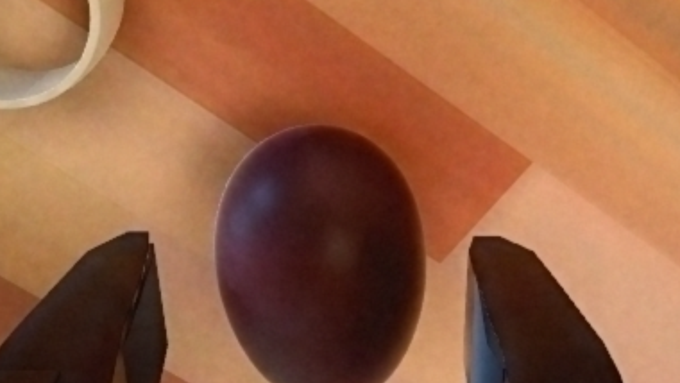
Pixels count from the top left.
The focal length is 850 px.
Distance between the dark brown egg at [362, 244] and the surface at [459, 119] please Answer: 0.041 m
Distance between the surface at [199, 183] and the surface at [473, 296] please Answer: 0.067 m
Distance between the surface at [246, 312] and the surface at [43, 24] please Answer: 0.068 m
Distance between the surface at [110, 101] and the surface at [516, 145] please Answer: 0.082 m
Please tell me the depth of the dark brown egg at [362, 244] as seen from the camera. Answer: 0.141 m
